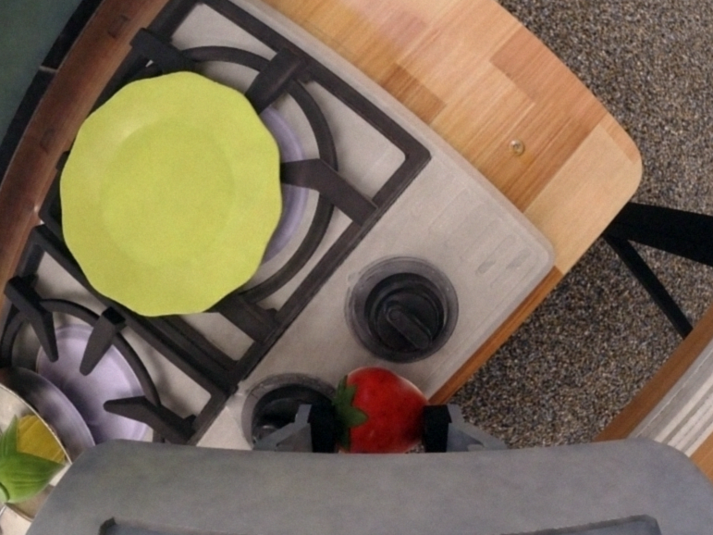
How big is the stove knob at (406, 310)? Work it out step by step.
Real span ≈ 3.5 cm
Edges: (376, 341), (434, 284)
Span in pixels = √((434 − 376)² + (341 − 284)²) = 81 px
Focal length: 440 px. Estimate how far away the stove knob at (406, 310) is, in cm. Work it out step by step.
Depth = focal length × real span ÷ span in pixels = 440 × 3.5 ÷ 81 = 19.0 cm
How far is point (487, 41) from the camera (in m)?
0.170
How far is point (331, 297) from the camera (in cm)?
19.5
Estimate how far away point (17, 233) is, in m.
0.194
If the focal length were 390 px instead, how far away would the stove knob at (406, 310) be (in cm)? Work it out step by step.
Depth = focal length × real span ÷ span in pixels = 390 × 3.5 ÷ 81 = 16.9 cm
